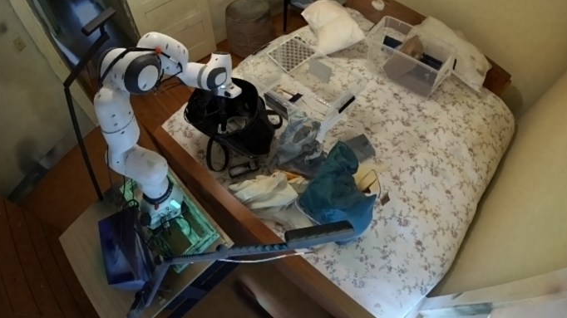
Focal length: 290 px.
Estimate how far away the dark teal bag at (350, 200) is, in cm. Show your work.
Real span ≈ 26.4 cm
Edges: (317, 174), (372, 217)
Apparent span = √((372 − 317)² + (217 − 174)²) = 70 px
Depth = focal length × real span ÷ apparent span = 290 × 26.4 ÷ 70 = 109.4 cm
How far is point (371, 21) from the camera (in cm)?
209.4
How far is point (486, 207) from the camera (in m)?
1.536
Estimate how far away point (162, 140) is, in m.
1.202
